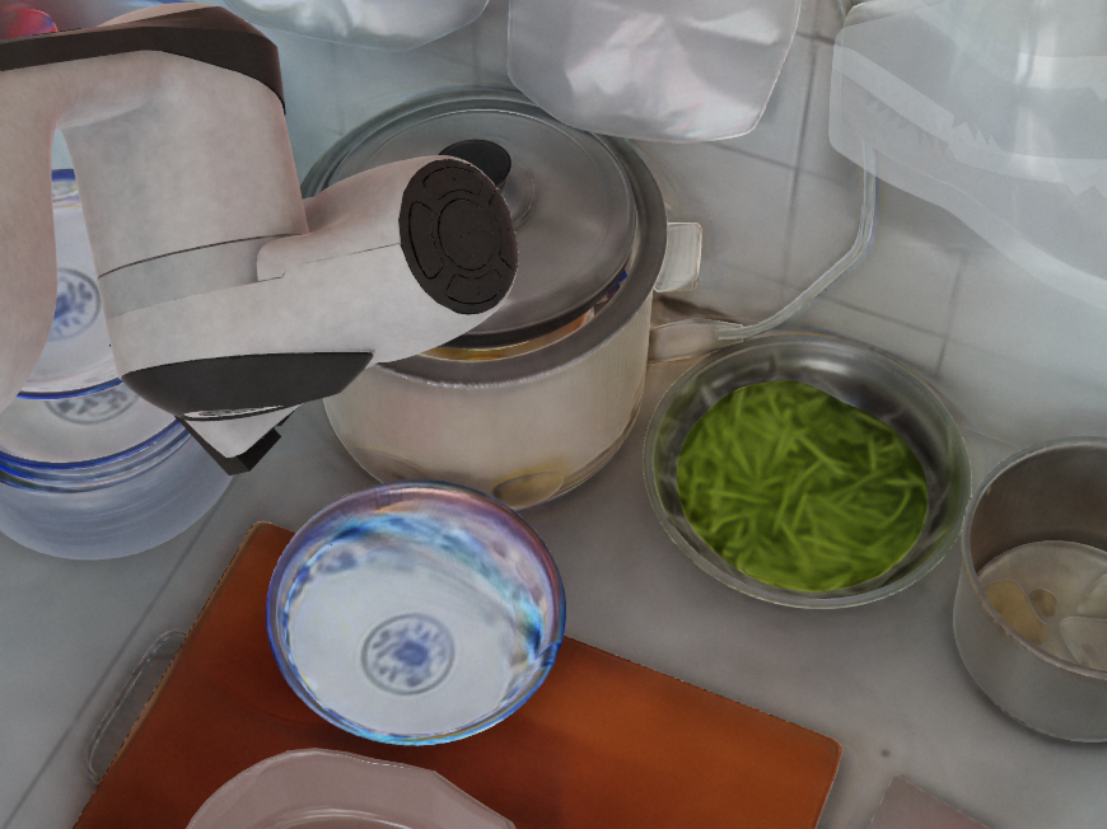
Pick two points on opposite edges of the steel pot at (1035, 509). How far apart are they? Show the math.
Physical span ≈ 16.5 cm
Opposite edges: (1030, 446), (1030, 726)
Span in pixels = 726 − 446 = 280 px
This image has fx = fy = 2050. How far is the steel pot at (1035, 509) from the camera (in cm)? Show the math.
Depth = focal length × physical span / span in pixels = 2050 × 16.5 / 280 = 120.8 cm
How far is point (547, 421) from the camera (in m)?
1.233
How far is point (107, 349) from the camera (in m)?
1.220
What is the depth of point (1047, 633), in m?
1.253
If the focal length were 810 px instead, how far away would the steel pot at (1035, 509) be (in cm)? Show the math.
Depth = focal length × physical span / span in pixels = 810 × 16.5 / 280 = 47.7 cm
